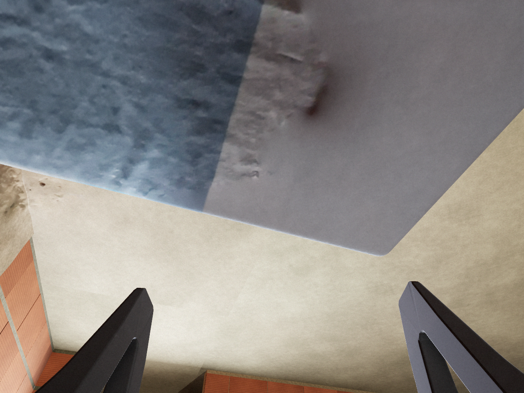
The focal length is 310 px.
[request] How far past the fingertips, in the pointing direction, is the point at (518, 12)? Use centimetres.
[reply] 13.3 cm
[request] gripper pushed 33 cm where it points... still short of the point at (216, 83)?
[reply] no
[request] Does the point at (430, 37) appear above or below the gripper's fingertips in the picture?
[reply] above
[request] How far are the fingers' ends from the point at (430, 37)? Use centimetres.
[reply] 17.0 cm
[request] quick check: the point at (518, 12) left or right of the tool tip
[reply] right
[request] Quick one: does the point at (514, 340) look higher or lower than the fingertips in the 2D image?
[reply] lower
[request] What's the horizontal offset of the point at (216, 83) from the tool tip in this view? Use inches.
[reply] 1.3 in left
